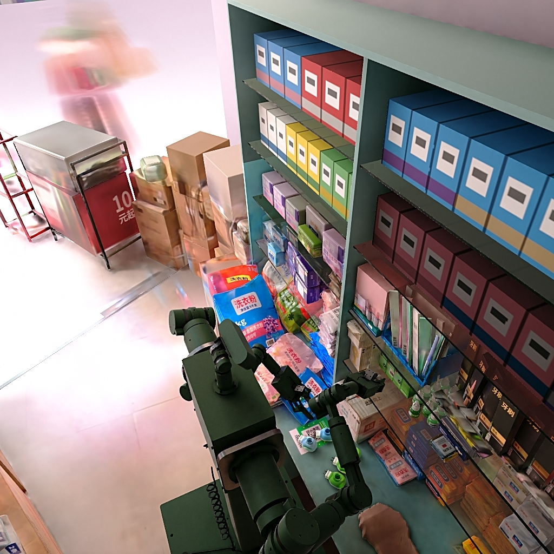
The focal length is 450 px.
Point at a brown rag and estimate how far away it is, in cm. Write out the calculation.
Position in the image: (395, 531)
Endpoints: (366, 540), (407, 524)
Span in pixels = √((407 − 366)² + (540 − 524)²) = 44 px
Actual span ≈ 15.7 cm
Depth = focal length × actual span ÷ span in pixels = 450 × 15.7 ÷ 44 = 160.6 cm
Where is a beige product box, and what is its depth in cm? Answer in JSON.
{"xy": [358, 361], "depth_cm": 177.7}
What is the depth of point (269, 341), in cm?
219.4
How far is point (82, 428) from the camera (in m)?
2.64
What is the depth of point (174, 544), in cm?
184.3
